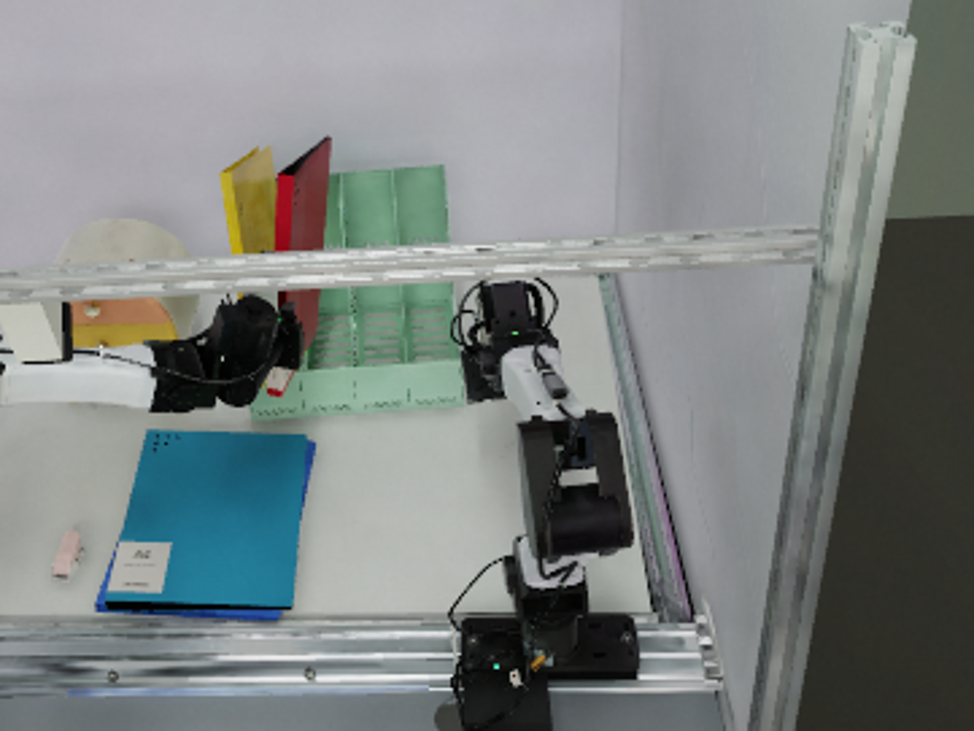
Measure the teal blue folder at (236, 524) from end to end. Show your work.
Physical span ~ 23.7 cm
Endpoints: (124, 518), (298, 528)
Span in the image = sqrt((298 - 124)**2 + (528 - 518)**2) = 174 px
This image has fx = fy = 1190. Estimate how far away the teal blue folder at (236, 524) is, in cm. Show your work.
Depth = focal length * physical span / span in the image = 1190 * 23.7 / 174 = 162.1 cm
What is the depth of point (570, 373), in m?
1.827
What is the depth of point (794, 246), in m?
0.796
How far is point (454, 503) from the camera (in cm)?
162.8
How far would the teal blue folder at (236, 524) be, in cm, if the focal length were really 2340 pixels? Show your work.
Depth = focal length * physical span / span in the image = 2340 * 23.7 / 174 = 318.7 cm
